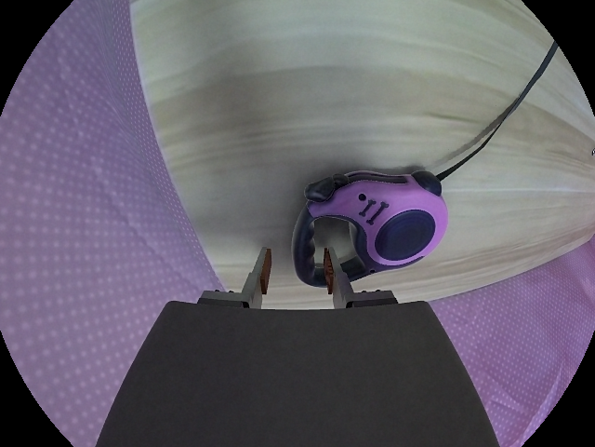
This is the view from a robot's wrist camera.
- As seen in the photo, which lies farther from the camera: the point at (393,430) or the point at (221,48)? Return JSON.
- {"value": "point at (221,48)"}
- Tell me which of the point at (357,130) and the point at (283,368) sits nearer to the lens. Return JSON.
- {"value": "point at (283,368)"}
- Depth check: which is nearer the camera, the point at (278,52) or the point at (267,338)? Return JSON.
- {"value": "point at (267,338)"}
- How far is the point at (393,430) to the point at (267,338) (cm)? A rough figure will do. Return JSON.
- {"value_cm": 6}
- Along the viewing direction, how far away is the point at (295,122) (cm)? A rough figure will do. Return JSON.
- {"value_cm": 12}
- What's the distance between the point at (357,130) and the point at (278,52) (cm)? A rough figure will do. Return JSON.
- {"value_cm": 7}
